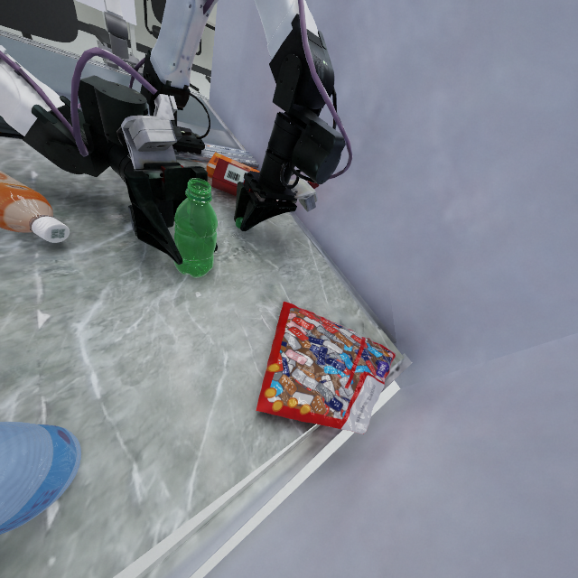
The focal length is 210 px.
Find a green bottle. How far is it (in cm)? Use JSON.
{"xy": [195, 214], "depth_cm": 27.4}
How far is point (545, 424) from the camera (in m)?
0.167
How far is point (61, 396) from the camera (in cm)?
22.1
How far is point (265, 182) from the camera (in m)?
0.388
